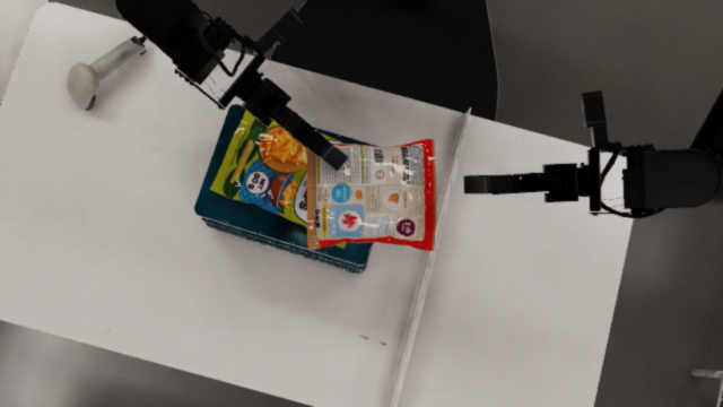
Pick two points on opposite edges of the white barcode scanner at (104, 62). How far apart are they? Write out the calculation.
True size ≈ 15.2 cm
Edges: (71, 99), (127, 39)
Apparent size = √((127 - 71)² + (99 - 39)²) = 82 px
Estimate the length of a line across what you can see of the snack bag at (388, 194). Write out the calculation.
True size ≈ 19.5 cm
Edges: (307, 196), (436, 194)
Apparent size = √((436 - 307)² + (196 - 194)²) = 129 px
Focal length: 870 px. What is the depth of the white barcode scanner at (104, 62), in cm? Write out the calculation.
Distance from the camera = focal length × true size / apparent size = 870 × 15.2 / 82 = 161.3 cm
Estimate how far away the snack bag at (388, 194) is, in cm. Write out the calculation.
Distance from the camera = focal length × true size / apparent size = 870 × 19.5 / 129 = 131.5 cm
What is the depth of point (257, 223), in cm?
144.2
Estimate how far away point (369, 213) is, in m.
1.290
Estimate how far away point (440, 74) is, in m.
2.145
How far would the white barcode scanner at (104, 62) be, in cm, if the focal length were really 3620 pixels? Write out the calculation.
Distance from the camera = focal length × true size / apparent size = 3620 × 15.2 / 82 = 671.0 cm
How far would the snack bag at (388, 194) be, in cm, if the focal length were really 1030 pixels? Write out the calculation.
Distance from the camera = focal length × true size / apparent size = 1030 × 19.5 / 129 = 155.7 cm
